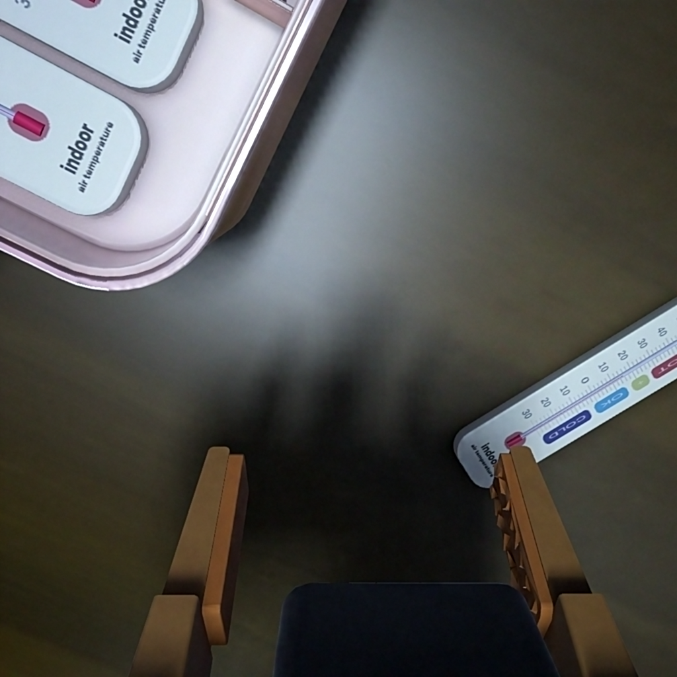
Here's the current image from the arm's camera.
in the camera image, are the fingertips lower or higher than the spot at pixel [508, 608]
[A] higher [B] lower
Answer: [A]
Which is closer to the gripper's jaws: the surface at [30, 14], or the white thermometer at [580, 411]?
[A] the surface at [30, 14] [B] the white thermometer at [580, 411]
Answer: [A]
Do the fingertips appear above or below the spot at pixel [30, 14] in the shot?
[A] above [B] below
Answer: [B]
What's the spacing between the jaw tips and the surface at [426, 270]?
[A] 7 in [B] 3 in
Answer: [A]
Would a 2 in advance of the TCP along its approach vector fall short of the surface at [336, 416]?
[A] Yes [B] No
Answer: [A]
